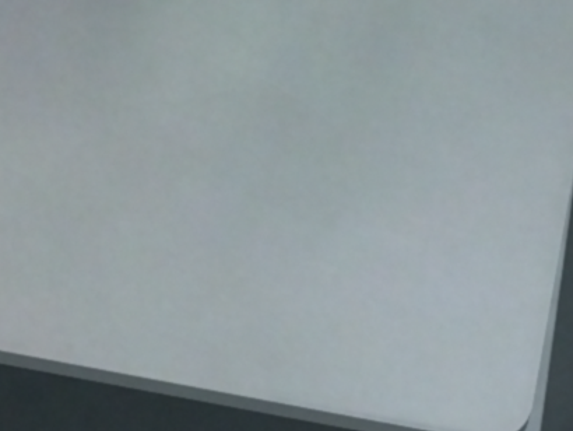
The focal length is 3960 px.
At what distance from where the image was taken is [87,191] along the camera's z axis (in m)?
2.926

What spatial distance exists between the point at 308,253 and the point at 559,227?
0.617 feet

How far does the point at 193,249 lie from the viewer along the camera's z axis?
2910 millimetres

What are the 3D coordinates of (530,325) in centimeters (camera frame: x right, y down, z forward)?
(17.8, 8.0, 289.6)

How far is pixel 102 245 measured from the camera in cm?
290.8

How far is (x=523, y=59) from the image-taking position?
298.8 cm

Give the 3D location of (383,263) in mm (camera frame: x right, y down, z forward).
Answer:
(71, 35, 2912)

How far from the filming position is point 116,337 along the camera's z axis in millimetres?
2878

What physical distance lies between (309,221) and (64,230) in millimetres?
180

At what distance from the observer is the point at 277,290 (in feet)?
9.511

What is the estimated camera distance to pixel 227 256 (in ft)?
9.543

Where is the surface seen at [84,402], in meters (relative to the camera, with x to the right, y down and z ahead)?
(-0.187, 0.173, 3.664)

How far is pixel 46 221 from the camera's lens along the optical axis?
291.4 cm

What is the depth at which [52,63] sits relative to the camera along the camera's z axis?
297.0 cm
